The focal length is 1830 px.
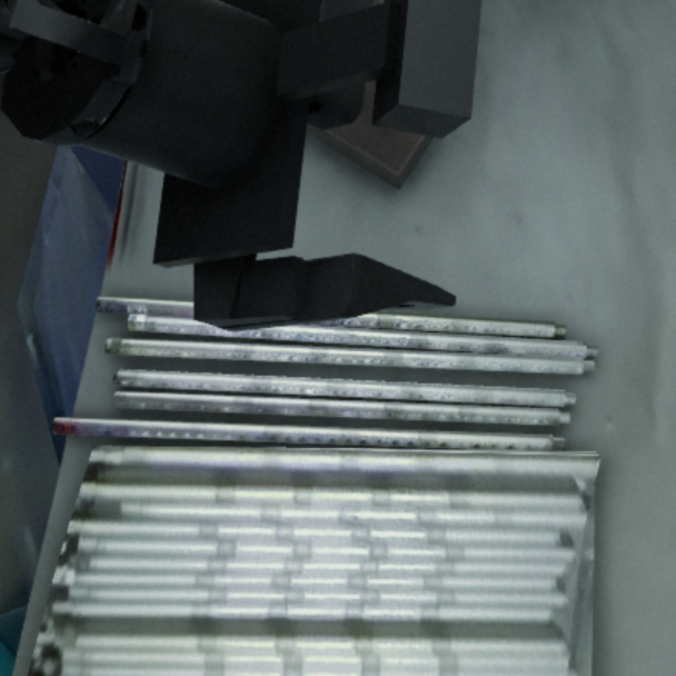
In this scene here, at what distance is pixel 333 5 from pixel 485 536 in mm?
326

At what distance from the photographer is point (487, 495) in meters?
0.840

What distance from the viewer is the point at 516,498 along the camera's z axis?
84.0 centimetres

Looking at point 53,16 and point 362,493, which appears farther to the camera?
point 362,493

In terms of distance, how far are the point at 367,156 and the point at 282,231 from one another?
30.2 centimetres

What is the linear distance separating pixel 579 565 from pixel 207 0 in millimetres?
372

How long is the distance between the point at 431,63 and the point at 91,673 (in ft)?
1.347

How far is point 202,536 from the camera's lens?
0.843 m

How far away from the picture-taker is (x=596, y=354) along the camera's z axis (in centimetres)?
85.9

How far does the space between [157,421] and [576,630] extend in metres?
0.216

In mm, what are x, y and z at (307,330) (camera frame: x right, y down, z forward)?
(-14, -4, 864)

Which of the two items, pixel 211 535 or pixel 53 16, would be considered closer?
pixel 53 16

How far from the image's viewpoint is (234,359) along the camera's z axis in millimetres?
867

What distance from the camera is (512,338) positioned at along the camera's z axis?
862 millimetres

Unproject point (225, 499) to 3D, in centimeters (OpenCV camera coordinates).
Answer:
(-5.1, 7.4, 84.5)

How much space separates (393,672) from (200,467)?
128 millimetres

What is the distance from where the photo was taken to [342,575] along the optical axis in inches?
32.94

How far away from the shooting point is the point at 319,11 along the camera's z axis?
579 mm

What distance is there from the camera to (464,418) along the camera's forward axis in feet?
2.805

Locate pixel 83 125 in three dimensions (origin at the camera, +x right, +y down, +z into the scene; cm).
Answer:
(-7.5, -6.3, 54.5)
